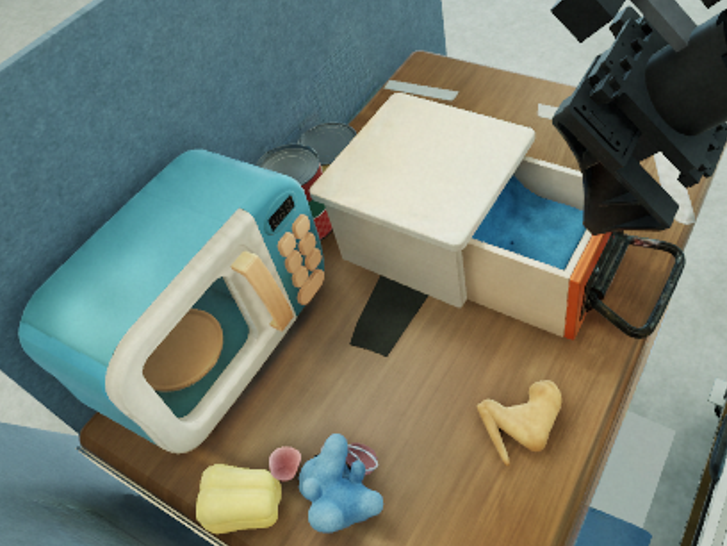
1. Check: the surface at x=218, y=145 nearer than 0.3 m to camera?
nope
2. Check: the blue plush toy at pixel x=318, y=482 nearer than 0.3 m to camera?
nope
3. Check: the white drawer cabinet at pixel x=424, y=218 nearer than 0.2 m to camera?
nope
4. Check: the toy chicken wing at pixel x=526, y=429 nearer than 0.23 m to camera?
nope
